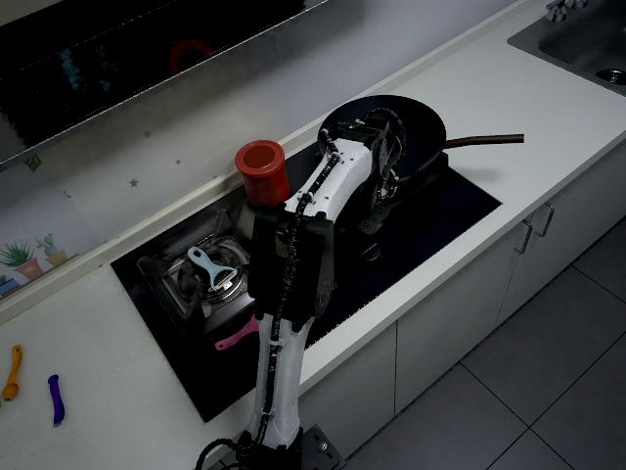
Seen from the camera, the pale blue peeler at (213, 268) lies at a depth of 101 cm.
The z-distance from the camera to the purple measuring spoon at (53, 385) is 94 cm.
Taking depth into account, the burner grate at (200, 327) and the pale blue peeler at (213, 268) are 13 cm apart.
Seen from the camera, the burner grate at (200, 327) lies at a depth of 95 cm.
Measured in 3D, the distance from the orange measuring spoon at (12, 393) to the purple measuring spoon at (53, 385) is 8 cm.
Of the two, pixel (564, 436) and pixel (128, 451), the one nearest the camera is pixel (128, 451).
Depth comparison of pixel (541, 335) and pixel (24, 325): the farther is pixel (541, 335).
